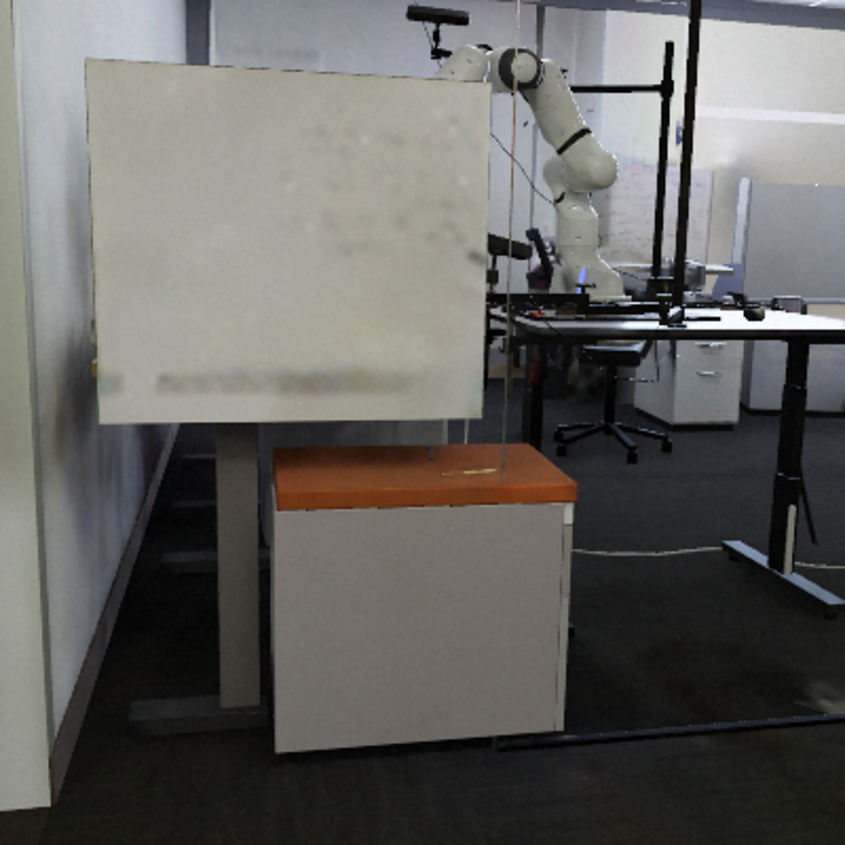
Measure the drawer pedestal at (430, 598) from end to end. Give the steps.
Real span ~ 58.0 cm
Edges: (270, 598), (567, 598)
Span in the image = 567 - 270 = 297 px
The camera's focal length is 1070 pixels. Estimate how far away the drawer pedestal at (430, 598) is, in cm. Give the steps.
Distance from the camera = focal length * real span / span in the image = 1070 * 58.0 / 297 = 209.0 cm
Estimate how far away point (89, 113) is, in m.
1.86
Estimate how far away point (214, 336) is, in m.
1.98
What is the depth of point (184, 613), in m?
2.86
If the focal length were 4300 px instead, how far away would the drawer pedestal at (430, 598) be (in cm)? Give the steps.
Distance from the camera = focal length * real span / span in the image = 4300 * 58.0 / 297 = 839.7 cm
